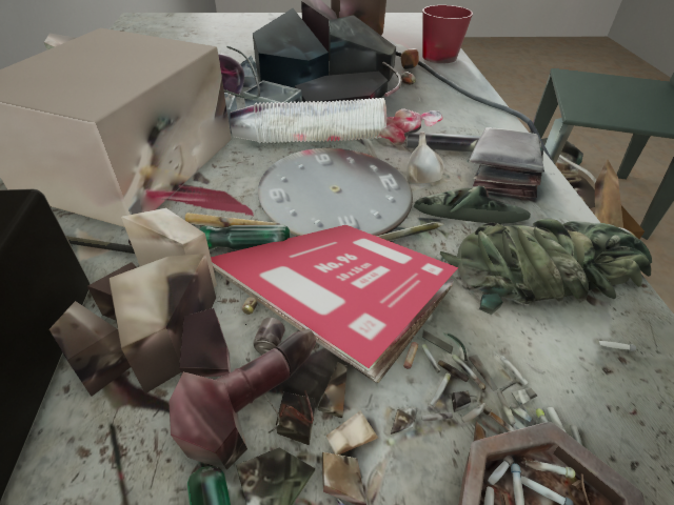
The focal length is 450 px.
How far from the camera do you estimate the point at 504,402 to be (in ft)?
1.176

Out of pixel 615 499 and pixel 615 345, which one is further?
pixel 615 345

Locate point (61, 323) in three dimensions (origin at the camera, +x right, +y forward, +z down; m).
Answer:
(-0.209, 0.340, 0.054)

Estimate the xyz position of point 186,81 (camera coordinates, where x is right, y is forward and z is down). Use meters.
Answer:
(-0.176, 0.525, -0.200)

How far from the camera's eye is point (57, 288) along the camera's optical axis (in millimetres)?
376

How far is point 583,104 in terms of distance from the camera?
1.707 meters

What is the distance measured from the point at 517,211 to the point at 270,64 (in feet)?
1.595

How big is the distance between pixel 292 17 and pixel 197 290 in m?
0.692

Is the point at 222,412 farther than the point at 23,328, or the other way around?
the point at 23,328

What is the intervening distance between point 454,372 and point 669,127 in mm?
1706

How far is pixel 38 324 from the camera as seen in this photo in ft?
1.138

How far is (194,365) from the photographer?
13.18 inches

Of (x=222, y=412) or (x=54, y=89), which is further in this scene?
(x=54, y=89)

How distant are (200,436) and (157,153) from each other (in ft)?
1.097

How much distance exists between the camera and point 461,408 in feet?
1.169

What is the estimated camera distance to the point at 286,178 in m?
0.580

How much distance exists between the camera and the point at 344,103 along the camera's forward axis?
61.8 cm
